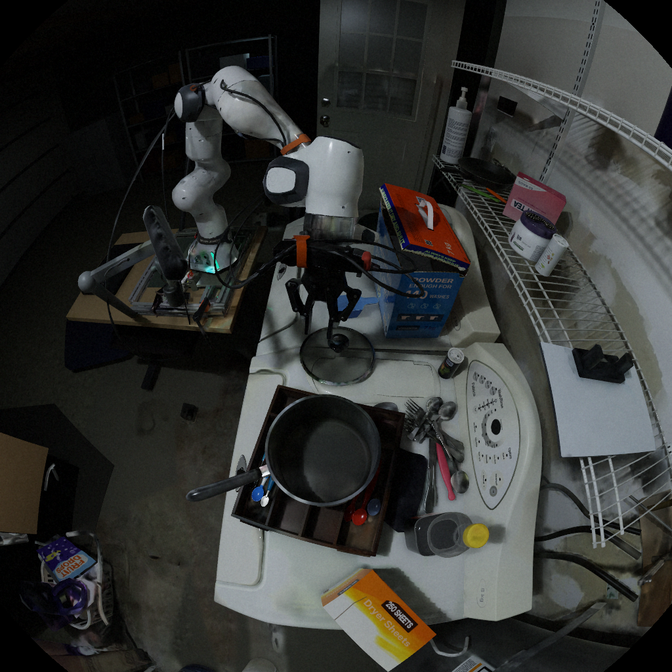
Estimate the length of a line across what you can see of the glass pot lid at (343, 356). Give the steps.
Physical size ~ 19.2 cm
Edge pixels: (299, 356), (375, 356)
Apparent size = 375 - 299 = 76 px
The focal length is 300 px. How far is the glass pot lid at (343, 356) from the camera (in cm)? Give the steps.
Distance from the camera = focal length * physical size / apparent size = 300 * 19.2 / 76 = 75.8 cm
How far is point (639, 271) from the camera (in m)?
0.417
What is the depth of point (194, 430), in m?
1.486
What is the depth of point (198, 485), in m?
1.309
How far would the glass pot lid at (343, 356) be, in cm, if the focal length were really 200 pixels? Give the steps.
Distance from the camera = focal length * physical size / apparent size = 200 * 19.2 / 76 = 50.5 cm
